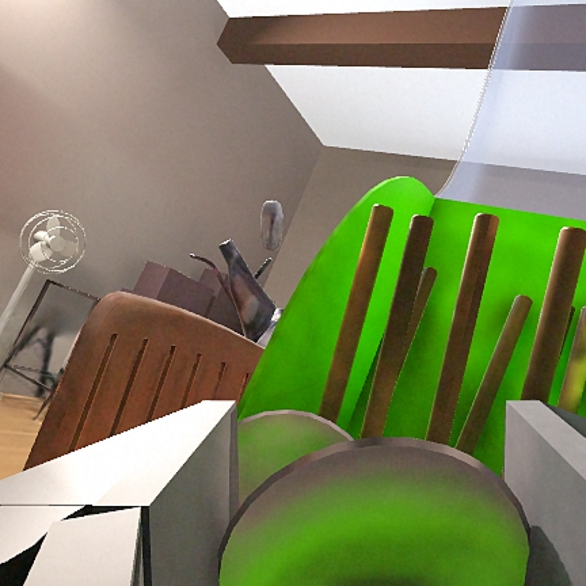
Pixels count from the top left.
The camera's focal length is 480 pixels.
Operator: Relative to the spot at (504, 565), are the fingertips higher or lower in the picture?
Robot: Higher.
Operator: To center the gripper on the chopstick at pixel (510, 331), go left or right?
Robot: Right.
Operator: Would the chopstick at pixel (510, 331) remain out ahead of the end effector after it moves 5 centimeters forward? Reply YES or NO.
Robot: YES.
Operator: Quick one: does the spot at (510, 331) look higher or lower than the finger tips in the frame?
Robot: Higher.
